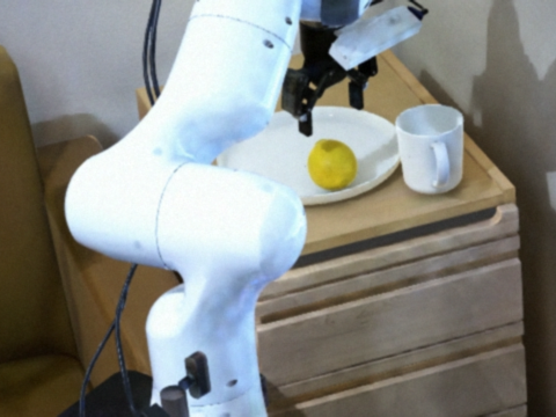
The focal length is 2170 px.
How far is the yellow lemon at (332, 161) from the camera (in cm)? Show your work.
Physical size ~ 7.1 cm
Edge pixels: (332, 139), (332, 191)
Apparent size = 191 - 139 = 52 px
Depth = focal length * physical size / apparent size = 2170 * 7.1 / 52 = 296.3 cm
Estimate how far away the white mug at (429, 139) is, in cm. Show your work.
Physical size ~ 12.5 cm
Edge pixels: (429, 104), (429, 193)
Apparent size = 193 - 104 = 89 px
Depth = focal length * physical size / apparent size = 2170 * 12.5 / 89 = 304.8 cm
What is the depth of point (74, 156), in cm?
323.6
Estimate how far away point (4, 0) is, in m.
3.384
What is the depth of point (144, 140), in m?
2.138
